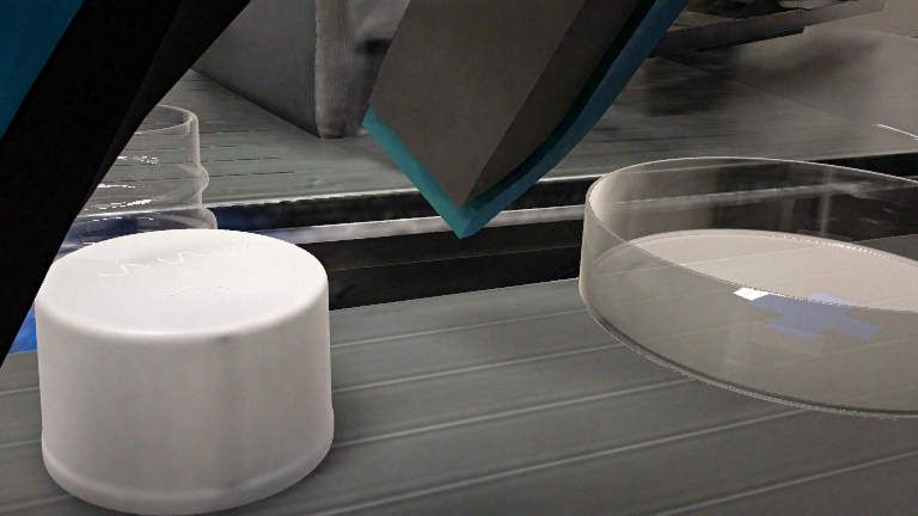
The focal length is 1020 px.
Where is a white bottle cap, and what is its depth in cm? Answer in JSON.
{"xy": [164, 407], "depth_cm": 12.4}
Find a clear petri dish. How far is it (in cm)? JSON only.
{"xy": [735, 240], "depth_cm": 23.5}
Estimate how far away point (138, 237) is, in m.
0.15
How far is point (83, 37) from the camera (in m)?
0.07
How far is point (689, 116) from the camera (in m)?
0.38
